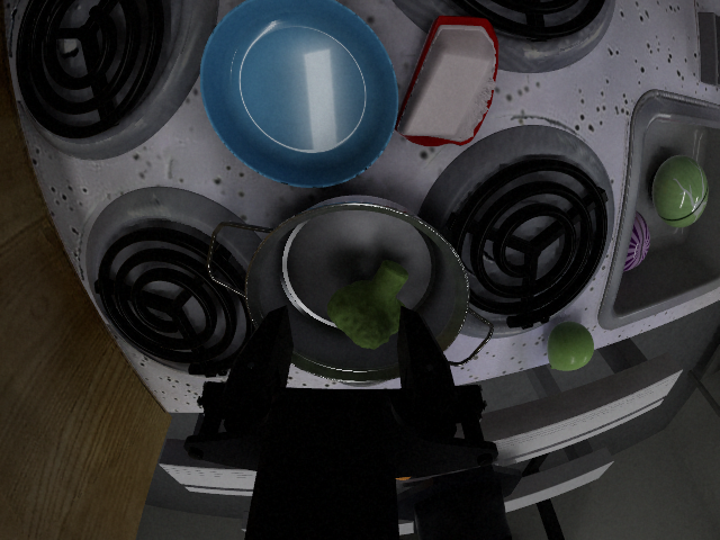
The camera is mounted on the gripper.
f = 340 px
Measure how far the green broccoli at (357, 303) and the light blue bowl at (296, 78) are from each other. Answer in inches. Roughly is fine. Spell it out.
Four inches.
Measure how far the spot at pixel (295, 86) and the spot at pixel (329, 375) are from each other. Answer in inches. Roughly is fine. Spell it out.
Six inches.
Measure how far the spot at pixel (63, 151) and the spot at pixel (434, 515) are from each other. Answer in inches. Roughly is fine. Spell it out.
Seventeen inches.
